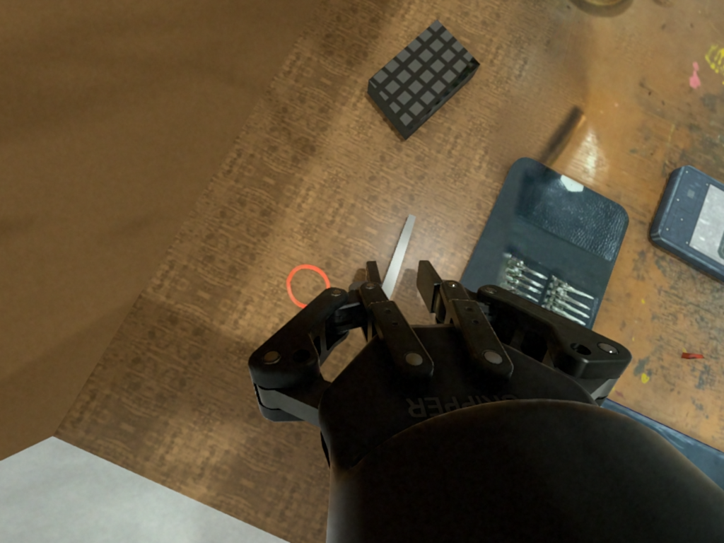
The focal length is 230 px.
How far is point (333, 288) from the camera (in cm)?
12.3
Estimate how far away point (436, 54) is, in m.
0.19
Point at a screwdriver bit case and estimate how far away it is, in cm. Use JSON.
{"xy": [571, 250], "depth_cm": 19.2}
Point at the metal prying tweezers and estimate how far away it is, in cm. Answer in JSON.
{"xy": [394, 264], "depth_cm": 17.9}
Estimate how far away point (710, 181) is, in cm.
20.5
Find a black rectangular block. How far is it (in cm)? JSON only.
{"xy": [421, 79], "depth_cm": 19.0}
